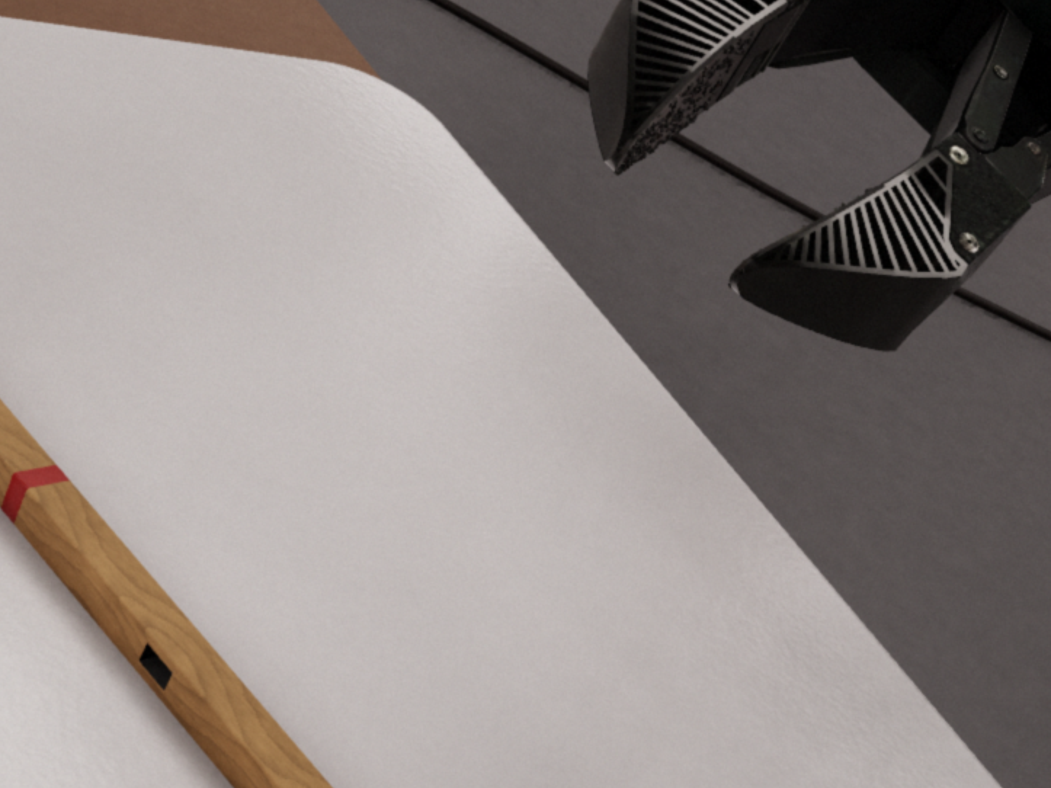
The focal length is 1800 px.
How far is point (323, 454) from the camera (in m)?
0.545
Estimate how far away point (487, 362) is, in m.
0.631
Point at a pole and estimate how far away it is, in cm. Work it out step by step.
Location: (243, 734)
Edge pixels: (170, 712), (227, 664)
Span in pixels = √((227 − 170)² + (712 − 664)²) = 75 px
True span ≈ 1.8 cm
Depth = focal length × true span / span in pixels = 1800 × 1.8 / 75 = 43.2 cm
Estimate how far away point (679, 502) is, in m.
0.629
